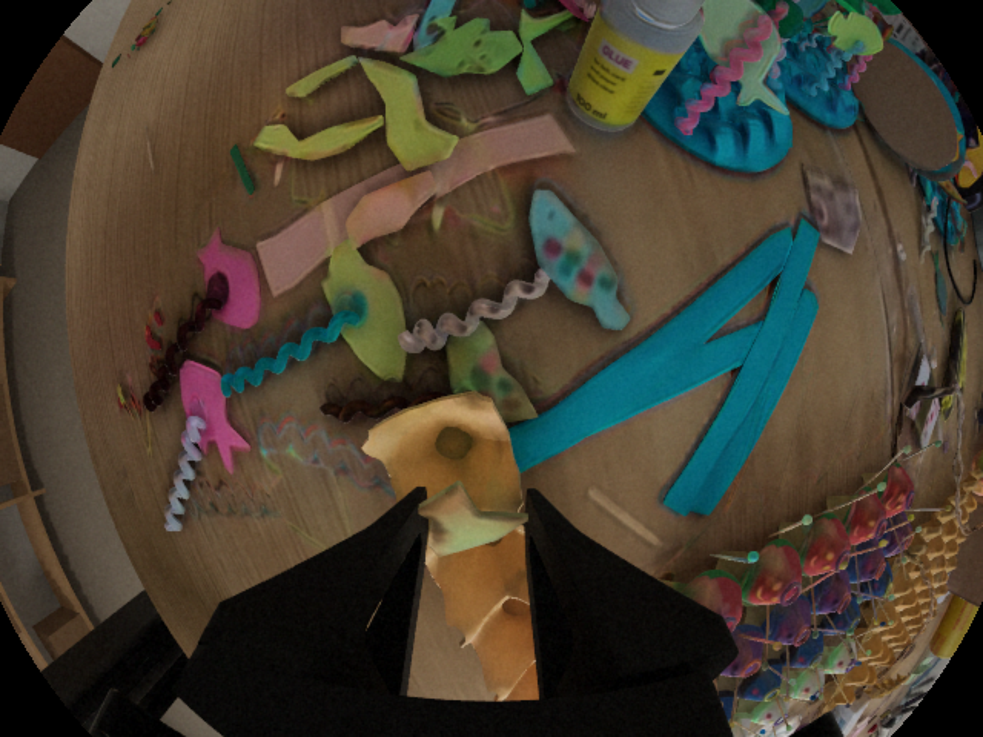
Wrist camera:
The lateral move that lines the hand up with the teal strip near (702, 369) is 0.11 m right.
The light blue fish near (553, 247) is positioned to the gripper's right.
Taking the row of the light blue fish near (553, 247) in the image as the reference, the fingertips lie below it.
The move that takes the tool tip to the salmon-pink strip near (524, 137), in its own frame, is 0.02 m right, 0.13 m up and 0.10 m forward.
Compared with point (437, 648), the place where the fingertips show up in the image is higher.
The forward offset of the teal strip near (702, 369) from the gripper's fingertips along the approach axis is 0.07 m.
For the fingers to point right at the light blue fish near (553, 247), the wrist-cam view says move up.
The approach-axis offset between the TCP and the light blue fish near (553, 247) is 0.08 m.
